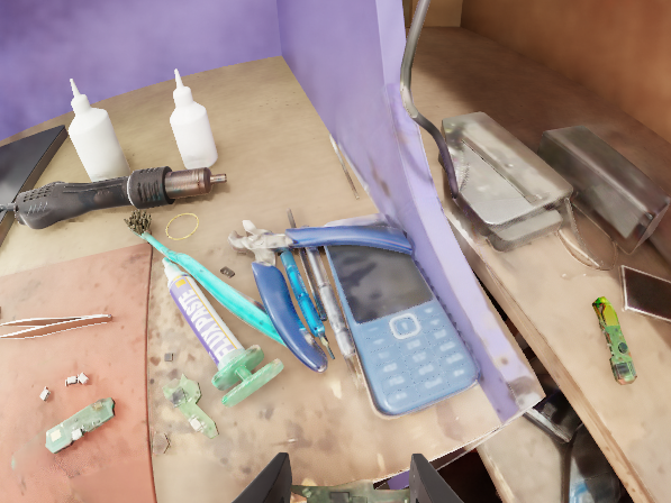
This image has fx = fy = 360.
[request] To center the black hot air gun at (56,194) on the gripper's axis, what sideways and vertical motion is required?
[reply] 26.2 cm to the left, then 7.0 cm up.
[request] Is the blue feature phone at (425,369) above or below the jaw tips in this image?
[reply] Above.
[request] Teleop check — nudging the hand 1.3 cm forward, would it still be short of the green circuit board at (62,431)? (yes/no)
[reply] Yes.
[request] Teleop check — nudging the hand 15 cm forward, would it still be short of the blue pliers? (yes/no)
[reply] No.
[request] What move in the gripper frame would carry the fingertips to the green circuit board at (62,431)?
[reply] 16.7 cm to the left, then 5.0 cm down, then 2.7 cm forward.
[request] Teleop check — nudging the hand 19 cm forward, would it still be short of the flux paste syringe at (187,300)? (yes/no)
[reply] No.
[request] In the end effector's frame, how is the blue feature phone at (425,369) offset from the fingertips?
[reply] 3.7 cm to the right, then 1.1 cm down, then 7.2 cm forward.
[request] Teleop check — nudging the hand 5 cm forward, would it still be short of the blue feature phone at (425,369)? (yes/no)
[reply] Yes.
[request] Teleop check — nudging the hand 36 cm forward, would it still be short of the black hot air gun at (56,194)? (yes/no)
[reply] No.
